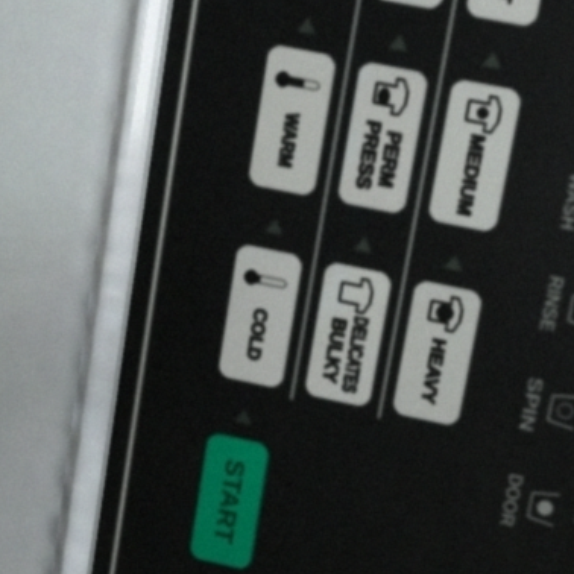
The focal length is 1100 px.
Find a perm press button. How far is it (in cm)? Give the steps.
Pixel: (389, 114)
Opposite edges: (370, 206), (395, 68)
Apparent size = √((395 − 370)² + (206 − 68)²) = 140 px
Physical size ≈ 2.3 cm
Depth = focal length × physical size ÷ apparent size = 1100 × 2.3 ÷ 140 = 18.1 cm
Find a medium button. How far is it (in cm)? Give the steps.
Pixel: (465, 154)
Opposite edges: (461, 226), (488, 85)
Apparent size = √((488 − 461)² + (226 − 85)²) = 144 px
Physical size ≈ 2.4 cm
Depth = focal length × physical size ÷ apparent size = 1100 × 2.4 ÷ 144 = 18.3 cm
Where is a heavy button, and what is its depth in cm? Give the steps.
Pixel: (439, 394)
Opposite edges: (424, 418), (449, 287)
Apparent size = √((449 − 424)² + (418 − 287)²) = 133 px
Physical size ≈ 2.3 cm
Depth = focal length × physical size ÷ apparent size = 1100 × 2.3 ÷ 133 = 19.0 cm
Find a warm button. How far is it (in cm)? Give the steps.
Pixel: (295, 145)
Opposite edges: (280, 189), (303, 50)
Apparent size = √((303 − 280)² + (189 − 50)²) = 141 px
Physical size ≈ 2.4 cm
Depth = focal length × physical size ÷ apparent size = 1100 × 2.4 ÷ 141 = 18.7 cm
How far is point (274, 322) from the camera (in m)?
0.188
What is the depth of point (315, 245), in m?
0.186
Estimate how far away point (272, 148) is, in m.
0.184
